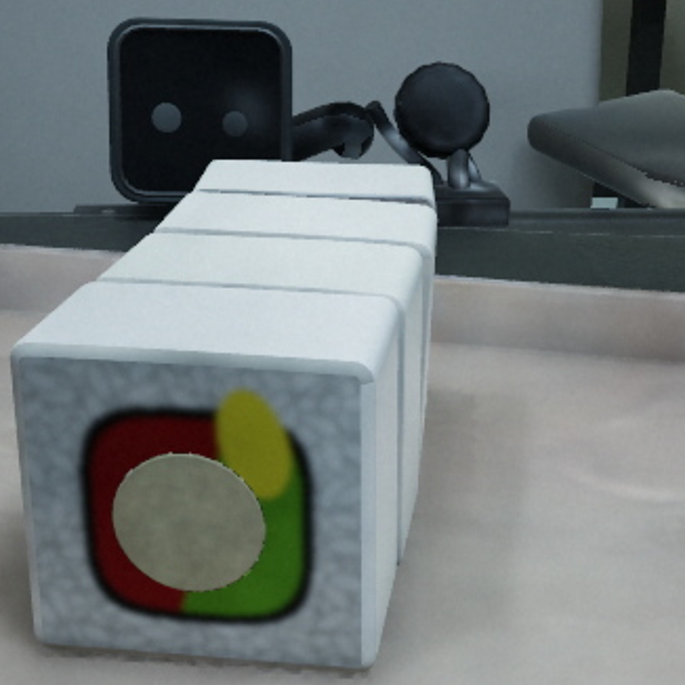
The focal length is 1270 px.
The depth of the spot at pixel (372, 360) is 5.0 in.
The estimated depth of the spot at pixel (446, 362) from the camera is 8.9 in.
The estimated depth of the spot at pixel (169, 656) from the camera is 5.5 in.
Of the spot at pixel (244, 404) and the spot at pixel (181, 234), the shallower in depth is the spot at pixel (244, 404).
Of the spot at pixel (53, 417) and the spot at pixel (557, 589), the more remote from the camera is the spot at pixel (557, 589).
